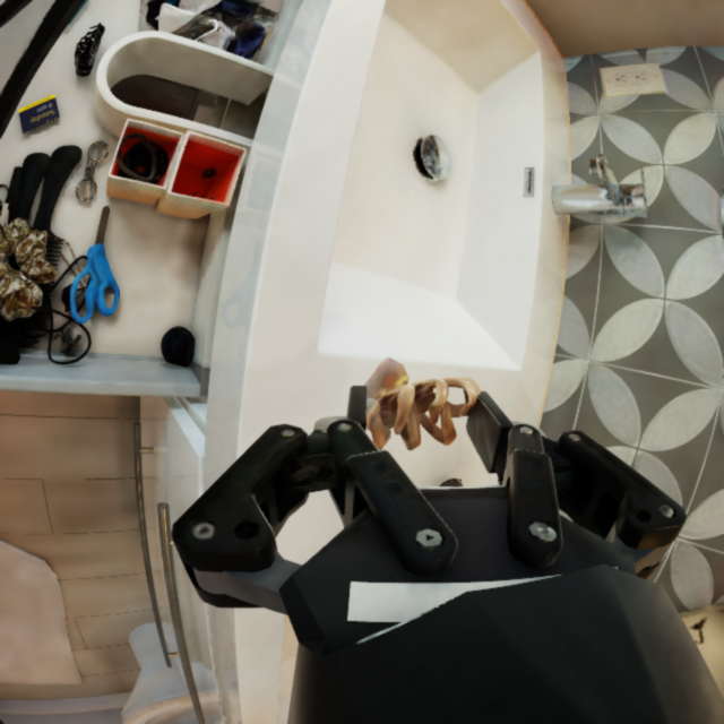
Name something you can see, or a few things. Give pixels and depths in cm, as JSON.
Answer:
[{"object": "open box", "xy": [192, 204], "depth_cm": 32.4}, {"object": "patterned scrunchie", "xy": [15, 298], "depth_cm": 23.0}, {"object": "brown hair clip", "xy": [402, 404], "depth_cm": 14.5}]

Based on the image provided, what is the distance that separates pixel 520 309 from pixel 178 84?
1.061 metres

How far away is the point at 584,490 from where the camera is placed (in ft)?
0.364

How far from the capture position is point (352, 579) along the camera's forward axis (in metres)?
0.063

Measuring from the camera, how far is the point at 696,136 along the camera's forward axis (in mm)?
318

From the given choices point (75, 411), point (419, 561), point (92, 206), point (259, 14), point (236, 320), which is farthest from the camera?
point (75, 411)

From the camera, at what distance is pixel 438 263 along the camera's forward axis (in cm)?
49.8

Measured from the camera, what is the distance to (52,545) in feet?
2.475

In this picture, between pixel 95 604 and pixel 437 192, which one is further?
pixel 95 604

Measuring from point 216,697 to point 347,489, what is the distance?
514 mm

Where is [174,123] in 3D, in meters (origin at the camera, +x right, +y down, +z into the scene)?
(-0.198, -0.252, 0.291)

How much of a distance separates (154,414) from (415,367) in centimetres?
40.1

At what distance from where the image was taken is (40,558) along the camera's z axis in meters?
0.715

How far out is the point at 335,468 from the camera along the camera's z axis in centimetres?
11.7

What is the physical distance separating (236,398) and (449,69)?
58.8 cm

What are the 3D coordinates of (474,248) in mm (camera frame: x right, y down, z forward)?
(171, -172, 514)

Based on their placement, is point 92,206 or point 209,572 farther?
point 92,206

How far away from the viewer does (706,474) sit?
0.329 meters
